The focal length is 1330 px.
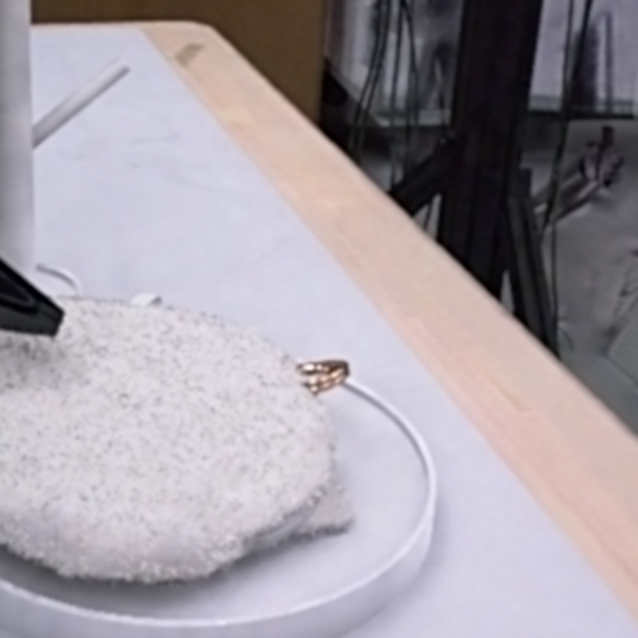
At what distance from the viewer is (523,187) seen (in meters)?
1.84

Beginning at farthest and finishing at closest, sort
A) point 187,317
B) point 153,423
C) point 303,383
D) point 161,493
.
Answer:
point 187,317
point 303,383
point 153,423
point 161,493

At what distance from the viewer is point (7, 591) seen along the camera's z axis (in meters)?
0.37

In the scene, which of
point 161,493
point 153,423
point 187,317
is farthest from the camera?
point 187,317

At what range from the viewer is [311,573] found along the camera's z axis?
0.39m

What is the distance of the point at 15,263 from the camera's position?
20.60 inches

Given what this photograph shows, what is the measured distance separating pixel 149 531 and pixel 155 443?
0.04 meters

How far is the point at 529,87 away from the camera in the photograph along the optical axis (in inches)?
70.18

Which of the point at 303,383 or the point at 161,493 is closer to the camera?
the point at 161,493

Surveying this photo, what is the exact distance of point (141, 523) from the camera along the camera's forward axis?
0.36 meters

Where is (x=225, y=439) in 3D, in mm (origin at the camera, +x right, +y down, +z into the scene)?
(-28, 36, 400)

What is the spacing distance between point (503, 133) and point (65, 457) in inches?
58.55

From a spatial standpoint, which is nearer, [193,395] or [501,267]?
[193,395]

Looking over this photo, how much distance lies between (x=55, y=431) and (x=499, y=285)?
60.99 inches

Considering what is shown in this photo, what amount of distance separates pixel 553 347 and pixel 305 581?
1.43 meters

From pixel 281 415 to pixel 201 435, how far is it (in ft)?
0.10

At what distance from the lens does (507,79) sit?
1.77 metres

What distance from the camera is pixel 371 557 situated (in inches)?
15.63

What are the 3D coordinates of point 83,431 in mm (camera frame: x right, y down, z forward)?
(-70, 33, 393)

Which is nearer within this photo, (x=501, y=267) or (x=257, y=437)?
(x=257, y=437)

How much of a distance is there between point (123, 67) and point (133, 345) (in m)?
0.13

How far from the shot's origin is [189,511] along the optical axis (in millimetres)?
362

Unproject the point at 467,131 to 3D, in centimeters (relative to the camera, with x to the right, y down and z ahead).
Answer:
(19.8, -25.1, 179.8)
